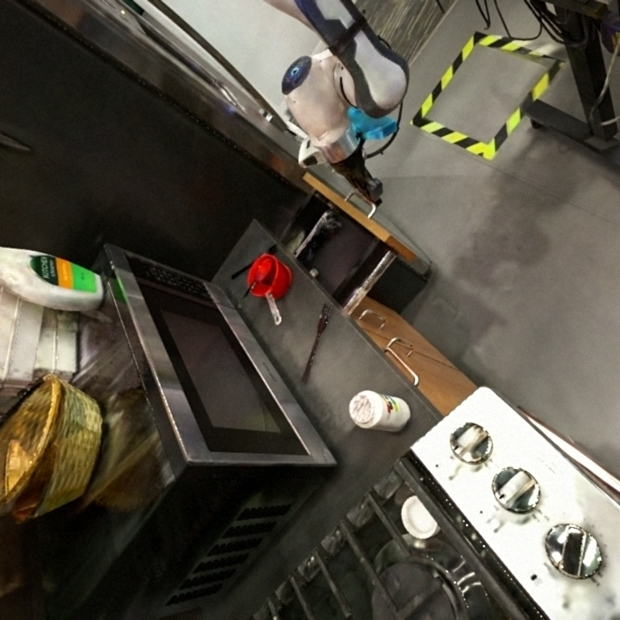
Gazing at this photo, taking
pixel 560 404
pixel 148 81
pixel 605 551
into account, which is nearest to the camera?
pixel 605 551

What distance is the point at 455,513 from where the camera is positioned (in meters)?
0.507

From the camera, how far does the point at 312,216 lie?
1.095 m

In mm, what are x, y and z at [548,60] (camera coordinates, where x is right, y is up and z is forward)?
(899, 939, 1598)

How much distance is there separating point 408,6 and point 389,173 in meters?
0.974

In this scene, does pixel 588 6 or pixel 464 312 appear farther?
pixel 464 312

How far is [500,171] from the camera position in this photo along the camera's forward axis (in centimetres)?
160.1

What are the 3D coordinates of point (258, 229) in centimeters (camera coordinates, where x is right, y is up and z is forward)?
(-12.7, 19.9, 104.9)

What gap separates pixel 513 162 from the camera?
157.9cm

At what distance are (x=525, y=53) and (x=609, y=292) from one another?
104.0cm

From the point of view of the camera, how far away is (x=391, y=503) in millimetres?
580

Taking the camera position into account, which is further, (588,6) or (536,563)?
(588,6)

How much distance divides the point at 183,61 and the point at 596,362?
1.406 m

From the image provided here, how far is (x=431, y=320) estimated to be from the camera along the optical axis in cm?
161.8

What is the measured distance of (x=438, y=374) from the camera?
3.610 ft

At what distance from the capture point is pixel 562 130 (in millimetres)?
1412

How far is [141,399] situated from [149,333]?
112mm
